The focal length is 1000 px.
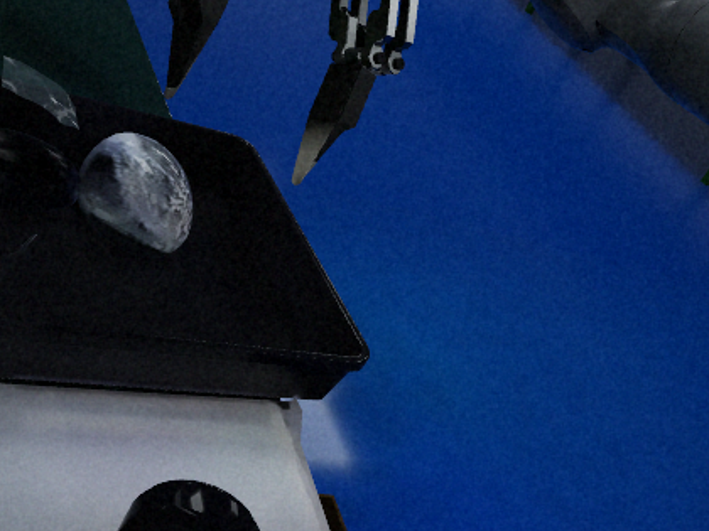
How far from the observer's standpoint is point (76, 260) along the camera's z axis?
752 mm

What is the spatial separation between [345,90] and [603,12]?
0.381 m

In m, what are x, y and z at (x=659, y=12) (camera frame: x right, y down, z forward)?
(0.217, -0.181, 0.694)

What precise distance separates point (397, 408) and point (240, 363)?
1.507 m

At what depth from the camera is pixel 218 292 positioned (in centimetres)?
80.4

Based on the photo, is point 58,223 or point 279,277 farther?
point 279,277

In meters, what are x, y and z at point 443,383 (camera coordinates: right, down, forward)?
(0.207, 0.276, 2.325)

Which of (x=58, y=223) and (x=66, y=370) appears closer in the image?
(x=66, y=370)

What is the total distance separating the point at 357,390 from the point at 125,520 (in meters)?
1.863

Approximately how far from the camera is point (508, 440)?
7.410ft

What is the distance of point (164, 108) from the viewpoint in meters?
1.039

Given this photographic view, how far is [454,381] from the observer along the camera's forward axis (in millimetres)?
2355

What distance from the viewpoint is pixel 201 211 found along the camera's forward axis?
2.944 feet

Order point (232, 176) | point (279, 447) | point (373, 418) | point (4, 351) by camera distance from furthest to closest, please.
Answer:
point (373, 418), point (232, 176), point (279, 447), point (4, 351)

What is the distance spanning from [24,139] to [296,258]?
230 mm

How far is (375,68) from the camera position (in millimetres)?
445

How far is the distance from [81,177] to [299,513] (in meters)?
0.327

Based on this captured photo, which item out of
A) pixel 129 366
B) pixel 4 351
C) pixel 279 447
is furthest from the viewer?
pixel 279 447

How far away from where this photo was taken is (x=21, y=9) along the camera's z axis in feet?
3.510

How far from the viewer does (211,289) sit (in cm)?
80.3

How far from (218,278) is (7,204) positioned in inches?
6.68

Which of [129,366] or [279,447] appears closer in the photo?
[129,366]

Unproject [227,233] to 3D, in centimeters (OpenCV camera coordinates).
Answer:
(-11.2, -2.8, 88.6)
